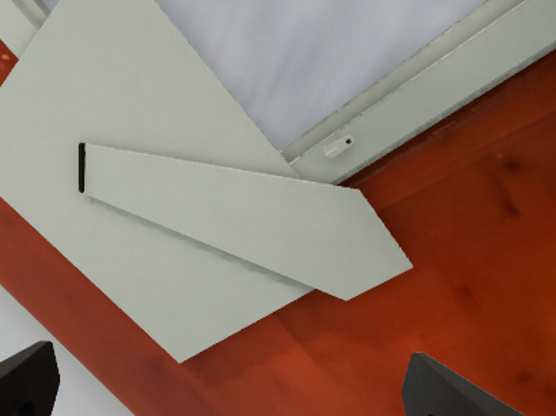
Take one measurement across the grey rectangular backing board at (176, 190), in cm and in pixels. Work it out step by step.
Actual size: about 25.3 cm
Endpoints: (25, 48), (294, 300)
Size in the image = sqrt((294 - 25)^2 + (300 - 48)^2) = 369 px
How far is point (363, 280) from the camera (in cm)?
31.9
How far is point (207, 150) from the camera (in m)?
0.302
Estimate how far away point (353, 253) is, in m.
0.309
